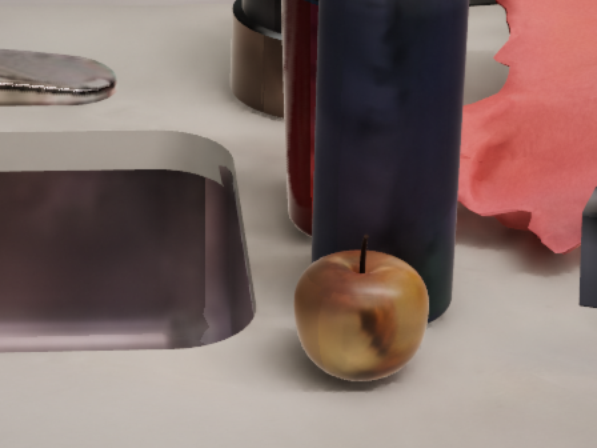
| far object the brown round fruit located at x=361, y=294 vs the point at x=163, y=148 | The point at x=163, y=148 |
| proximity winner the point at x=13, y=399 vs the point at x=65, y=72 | The point at x=13, y=399 |
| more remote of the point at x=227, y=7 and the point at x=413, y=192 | The point at x=227, y=7 |
